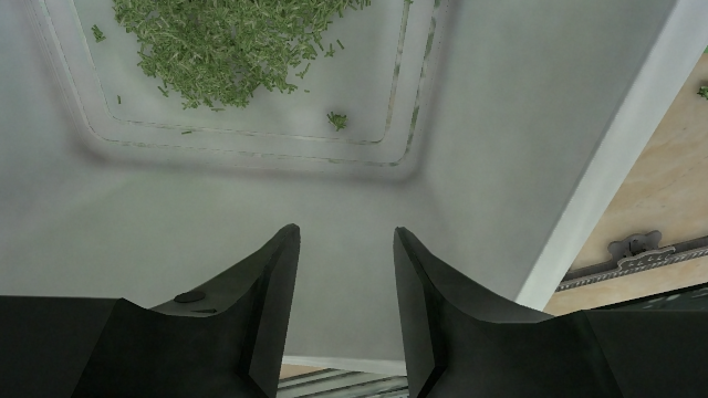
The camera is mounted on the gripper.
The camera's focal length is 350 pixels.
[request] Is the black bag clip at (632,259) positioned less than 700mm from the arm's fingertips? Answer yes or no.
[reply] yes
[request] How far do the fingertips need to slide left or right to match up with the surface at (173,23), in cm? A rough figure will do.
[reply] 11cm to the left
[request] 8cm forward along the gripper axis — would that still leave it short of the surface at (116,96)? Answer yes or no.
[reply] yes
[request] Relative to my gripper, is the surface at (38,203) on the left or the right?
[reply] left
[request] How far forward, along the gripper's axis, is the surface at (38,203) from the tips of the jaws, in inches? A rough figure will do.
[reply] 2in
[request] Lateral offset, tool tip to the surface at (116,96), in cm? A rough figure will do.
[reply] 16cm to the left
